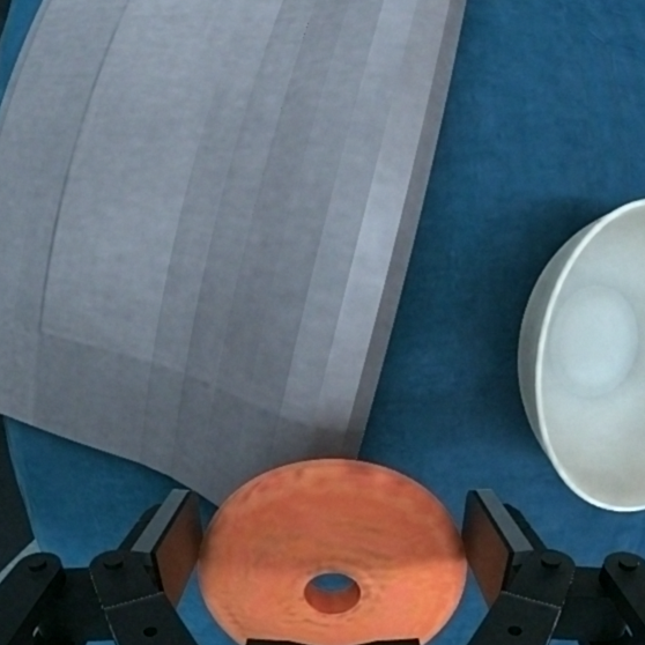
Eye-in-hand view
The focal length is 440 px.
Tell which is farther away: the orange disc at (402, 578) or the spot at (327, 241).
The spot at (327, 241).
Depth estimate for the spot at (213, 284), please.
170 mm.
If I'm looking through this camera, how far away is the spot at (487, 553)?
100 mm.
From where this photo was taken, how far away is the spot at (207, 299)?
171 mm.
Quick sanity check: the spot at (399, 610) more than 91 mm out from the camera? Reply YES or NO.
YES.
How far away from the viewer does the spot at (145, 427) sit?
183 mm.
